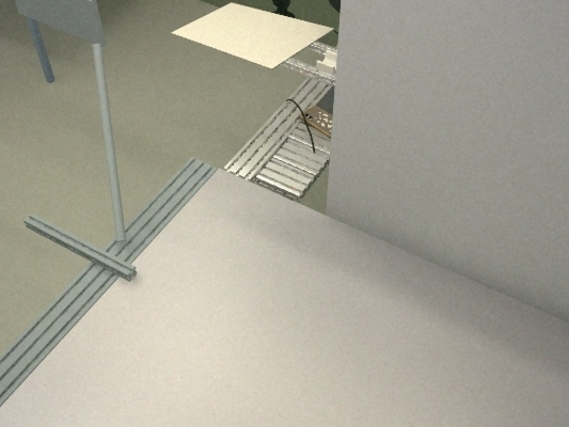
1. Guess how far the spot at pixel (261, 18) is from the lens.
It's roughly 5.9 ft from the lens.
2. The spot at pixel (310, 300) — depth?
The depth is 5.6 ft.
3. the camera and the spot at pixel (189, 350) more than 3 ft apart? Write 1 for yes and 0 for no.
1
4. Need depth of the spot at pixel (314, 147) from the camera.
Estimated at 6.7 ft.
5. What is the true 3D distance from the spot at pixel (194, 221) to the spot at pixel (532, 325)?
Roughly 2.9 ft in a straight line.
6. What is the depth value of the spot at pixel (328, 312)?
Maybe 5.5 ft.
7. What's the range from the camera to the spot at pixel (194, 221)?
Close to 6.1 ft.
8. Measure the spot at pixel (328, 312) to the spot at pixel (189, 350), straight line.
Just about 1.1 ft.
